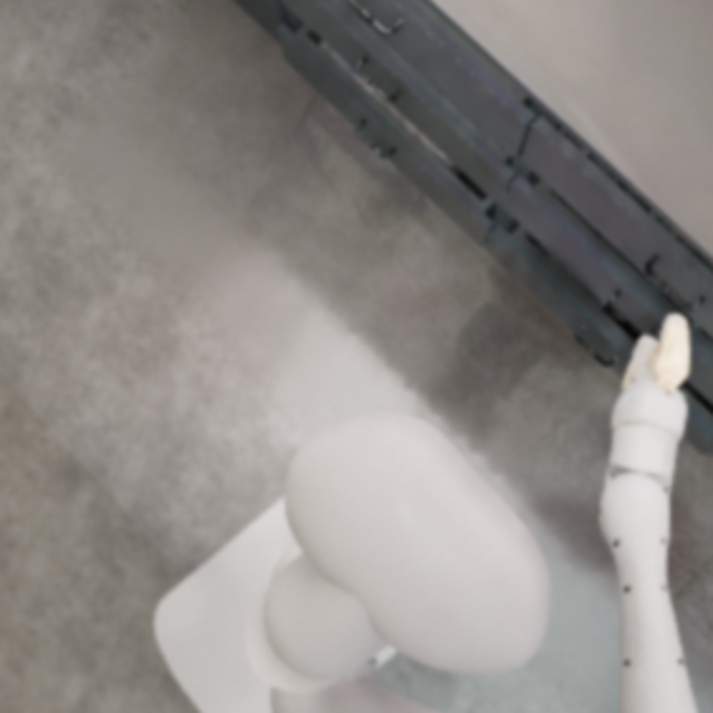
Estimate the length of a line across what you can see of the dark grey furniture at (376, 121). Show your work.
Actual size ≈ 59.9 cm
Edge pixels: (276, 28), (492, 230)
Size in pixels = sqrt((492 - 276)^2 + (230 - 28)^2) = 296 px
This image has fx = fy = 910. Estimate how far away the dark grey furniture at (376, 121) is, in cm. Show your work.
Depth = focal length * actual size / size in pixels = 910 * 59.9 / 296 = 184.2 cm
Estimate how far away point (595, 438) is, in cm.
194.2
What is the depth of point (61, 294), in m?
2.05
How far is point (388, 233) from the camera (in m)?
2.03
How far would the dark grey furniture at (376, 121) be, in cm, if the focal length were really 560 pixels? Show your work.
Depth = focal length * actual size / size in pixels = 560 * 59.9 / 296 = 113.3 cm
